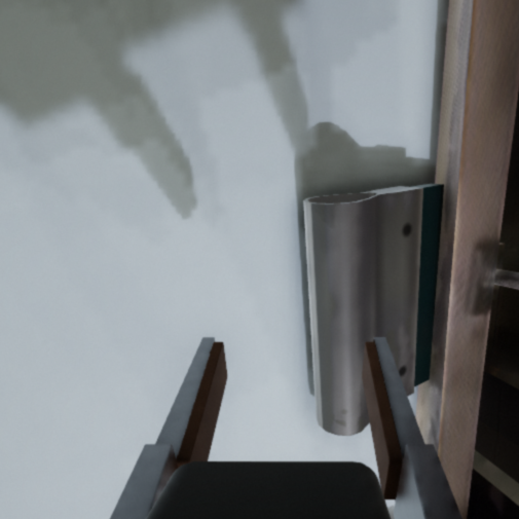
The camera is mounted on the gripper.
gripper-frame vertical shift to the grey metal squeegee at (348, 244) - up 2.0 cm
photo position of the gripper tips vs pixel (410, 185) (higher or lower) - lower
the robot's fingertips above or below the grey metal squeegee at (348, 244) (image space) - below
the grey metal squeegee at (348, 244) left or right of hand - right
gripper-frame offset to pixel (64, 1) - left 7.3 cm, up 10.0 cm and forward 5.4 cm
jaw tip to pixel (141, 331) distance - 7.6 cm
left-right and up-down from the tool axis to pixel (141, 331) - left 6.5 cm and down 1.4 cm
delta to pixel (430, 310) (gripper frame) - right 7.2 cm, down 3.4 cm and forward 8.5 cm
